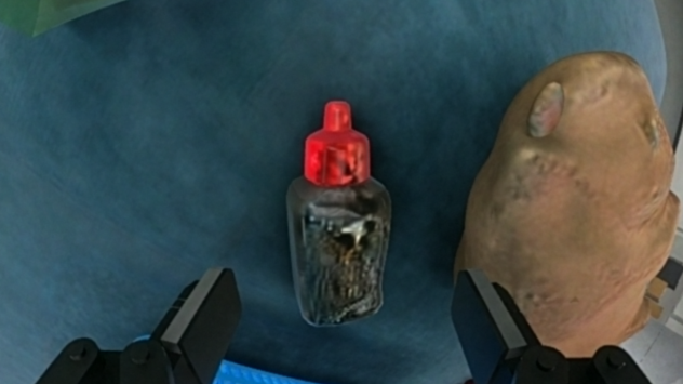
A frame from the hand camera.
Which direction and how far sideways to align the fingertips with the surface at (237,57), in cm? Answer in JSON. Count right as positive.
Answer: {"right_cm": -5.0}
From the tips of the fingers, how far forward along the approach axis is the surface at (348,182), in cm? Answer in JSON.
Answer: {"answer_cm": 4.0}
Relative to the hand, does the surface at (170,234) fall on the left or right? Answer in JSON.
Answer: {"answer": "left"}
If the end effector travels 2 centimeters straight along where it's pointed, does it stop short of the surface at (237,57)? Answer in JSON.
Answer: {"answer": true}
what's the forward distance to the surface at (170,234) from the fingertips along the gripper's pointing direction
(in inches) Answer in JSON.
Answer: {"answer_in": 1.5}
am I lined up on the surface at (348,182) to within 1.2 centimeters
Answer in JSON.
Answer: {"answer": false}
